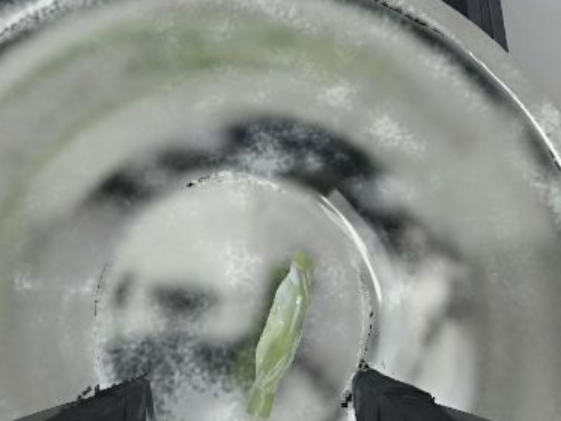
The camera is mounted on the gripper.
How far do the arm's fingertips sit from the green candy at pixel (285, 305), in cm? 5.1 cm.
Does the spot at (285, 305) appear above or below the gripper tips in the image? Above.
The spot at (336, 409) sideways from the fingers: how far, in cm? Right 3.3 cm.
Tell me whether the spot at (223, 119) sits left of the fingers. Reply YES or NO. YES.
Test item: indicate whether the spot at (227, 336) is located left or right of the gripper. Left.
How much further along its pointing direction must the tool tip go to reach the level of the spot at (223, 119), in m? 0.082 m.
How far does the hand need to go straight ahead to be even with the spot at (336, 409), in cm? 5.3 cm.
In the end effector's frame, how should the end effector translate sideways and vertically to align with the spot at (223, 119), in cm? Left 1.5 cm, then up 6.9 cm.
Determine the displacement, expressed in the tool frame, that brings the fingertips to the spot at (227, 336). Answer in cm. Left 1.3 cm, then down 1.8 cm, then forward 5.7 cm.
